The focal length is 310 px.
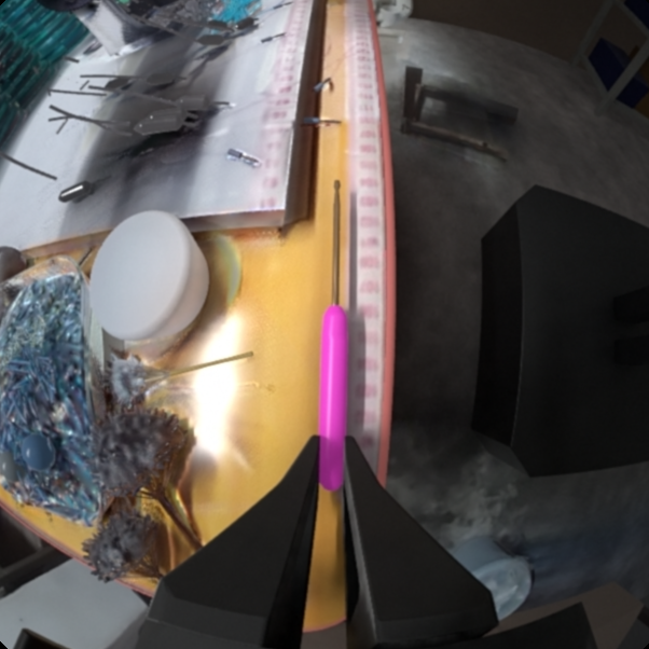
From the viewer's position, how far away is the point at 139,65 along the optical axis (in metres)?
0.147

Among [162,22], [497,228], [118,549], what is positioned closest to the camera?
[118,549]

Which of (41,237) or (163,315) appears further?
(41,237)

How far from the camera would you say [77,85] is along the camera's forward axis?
0.157 meters

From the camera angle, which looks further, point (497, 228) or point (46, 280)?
point (497, 228)

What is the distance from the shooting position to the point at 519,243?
0.519 m

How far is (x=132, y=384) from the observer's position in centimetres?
11.9

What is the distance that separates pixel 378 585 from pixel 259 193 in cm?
12.8

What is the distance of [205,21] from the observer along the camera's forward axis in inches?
5.90

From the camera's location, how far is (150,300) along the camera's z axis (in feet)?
0.331

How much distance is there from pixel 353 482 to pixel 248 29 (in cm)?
25.5

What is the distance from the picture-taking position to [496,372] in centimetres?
58.2

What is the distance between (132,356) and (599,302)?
761mm

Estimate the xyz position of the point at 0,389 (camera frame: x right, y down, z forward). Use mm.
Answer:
(-172, 35, 100)

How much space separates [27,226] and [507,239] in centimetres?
74.2

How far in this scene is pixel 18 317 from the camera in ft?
0.390

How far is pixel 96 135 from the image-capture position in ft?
0.451

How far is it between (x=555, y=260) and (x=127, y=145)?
686 mm

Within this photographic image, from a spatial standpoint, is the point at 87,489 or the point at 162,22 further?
the point at 162,22

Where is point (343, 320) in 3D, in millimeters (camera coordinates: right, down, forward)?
(6, -1, 107)

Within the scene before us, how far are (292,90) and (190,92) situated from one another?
63 mm

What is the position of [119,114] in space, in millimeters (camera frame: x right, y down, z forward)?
(-131, -134, 138)

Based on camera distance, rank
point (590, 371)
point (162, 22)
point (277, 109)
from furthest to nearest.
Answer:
point (590, 371), point (162, 22), point (277, 109)
